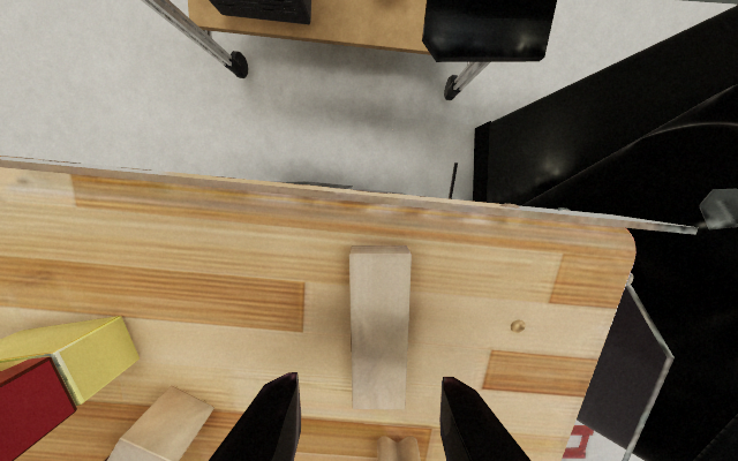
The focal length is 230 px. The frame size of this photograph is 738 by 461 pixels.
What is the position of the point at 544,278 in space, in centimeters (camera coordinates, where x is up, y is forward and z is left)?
(-2.6, 12.3, -9.5)

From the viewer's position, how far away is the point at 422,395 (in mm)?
140

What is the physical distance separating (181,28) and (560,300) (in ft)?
2.078

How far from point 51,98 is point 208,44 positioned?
0.544 m

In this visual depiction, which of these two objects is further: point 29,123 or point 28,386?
point 29,123

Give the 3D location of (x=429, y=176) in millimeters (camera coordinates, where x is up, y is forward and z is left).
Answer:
(149, 637, -168)

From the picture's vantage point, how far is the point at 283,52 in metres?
0.572

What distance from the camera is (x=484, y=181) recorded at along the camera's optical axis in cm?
57.3

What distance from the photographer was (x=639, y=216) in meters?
0.223

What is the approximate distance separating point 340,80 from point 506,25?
0.566 m

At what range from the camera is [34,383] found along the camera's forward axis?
0.306 ft

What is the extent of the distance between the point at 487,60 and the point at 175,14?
20.40 inches

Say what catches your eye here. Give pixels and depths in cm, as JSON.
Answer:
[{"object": "wooden rectangular block", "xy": [385, 365], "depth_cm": 11.9}, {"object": "wooden cube", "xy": [170, 417], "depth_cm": 12.6}, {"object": "yellow block", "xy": [93, 360], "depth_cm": 11.3}]

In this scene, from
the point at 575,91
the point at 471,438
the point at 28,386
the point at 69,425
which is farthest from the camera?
the point at 575,91

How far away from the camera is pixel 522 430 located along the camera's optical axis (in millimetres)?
146

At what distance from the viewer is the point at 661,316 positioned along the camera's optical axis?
0.686 feet

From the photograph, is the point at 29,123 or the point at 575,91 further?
the point at 29,123

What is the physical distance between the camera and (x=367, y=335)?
115 mm
